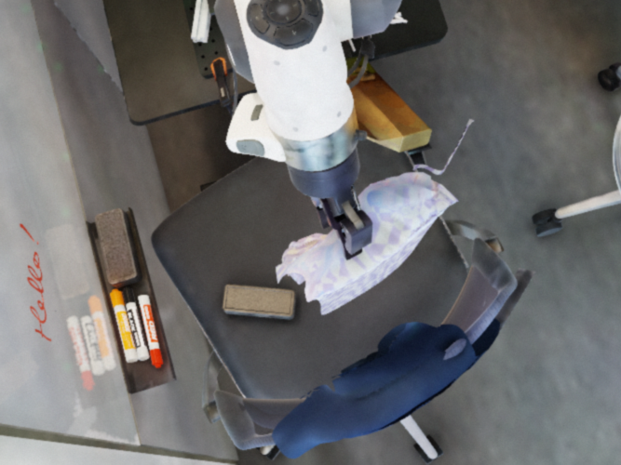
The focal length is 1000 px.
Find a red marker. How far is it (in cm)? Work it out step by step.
Pixel: (152, 330)
Edges: (142, 294), (154, 348)
Size in pixels = sqrt((154 - 142)^2 + (348 - 294)^2) = 55 px
True size: about 9.2 cm
Depth = focal length * true size / size in pixels = 1000 * 9.2 / 55 = 167.3 cm
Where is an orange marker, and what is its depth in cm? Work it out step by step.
Pixel: (123, 329)
Edges: (118, 305), (133, 362)
Size in pixels = sqrt((133 - 118)^2 + (362 - 305)^2) = 59 px
True size: about 9.8 cm
Depth = focal length * true size / size in pixels = 1000 * 9.8 / 59 = 166.1 cm
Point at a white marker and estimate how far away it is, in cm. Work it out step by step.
Pixel: (136, 334)
Edges: (130, 302), (144, 359)
Size in pixels = sqrt((144 - 130)^2 + (359 - 302)^2) = 59 px
True size: about 9.8 cm
Depth = focal length * true size / size in pixels = 1000 * 9.8 / 59 = 166.1 cm
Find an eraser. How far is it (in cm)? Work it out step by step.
Pixel: (119, 269)
Edges: (109, 211), (126, 285)
Size in pixels = sqrt((126 - 109)^2 + (285 - 211)^2) = 76 px
True size: about 13.0 cm
Depth = focal length * true size / size in pixels = 1000 * 13.0 / 76 = 171.1 cm
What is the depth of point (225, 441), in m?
2.384
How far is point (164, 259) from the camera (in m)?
1.864
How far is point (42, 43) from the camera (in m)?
1.831
